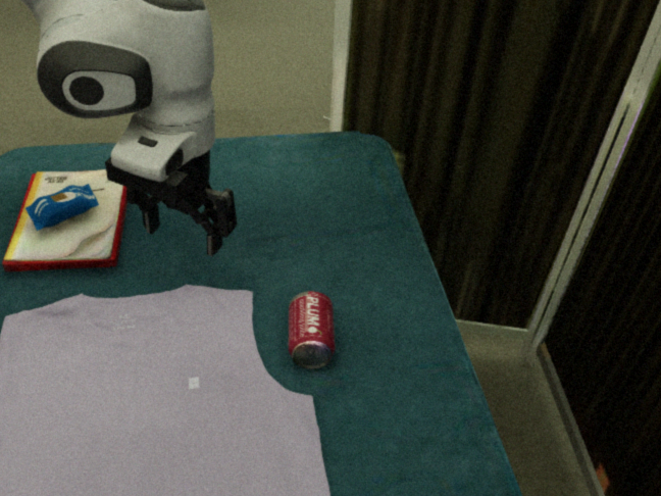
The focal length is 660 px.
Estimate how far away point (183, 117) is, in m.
0.711
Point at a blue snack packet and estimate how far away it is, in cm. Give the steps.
Pixel: (70, 199)
Edge pixels: (31, 218), (92, 191)
Apparent size = √((92 - 31)² + (218 - 191)²) = 67 px
Real size ≈ 10.2 cm
Distance = focal length × real size / apparent size = 660 × 10.2 / 67 = 100.5 cm
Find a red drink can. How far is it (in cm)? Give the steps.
Pixel: (304, 327)
Edge pixels: (312, 291), (312, 369)
Apparent size = 369 - 291 = 78 px
Real size ≈ 10.2 cm
Distance = focal length × real size / apparent size = 660 × 10.2 / 78 = 86.3 cm
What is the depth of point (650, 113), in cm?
118.9
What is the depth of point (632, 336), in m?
1.261
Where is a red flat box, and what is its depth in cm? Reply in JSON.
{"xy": [114, 253], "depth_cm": 98.3}
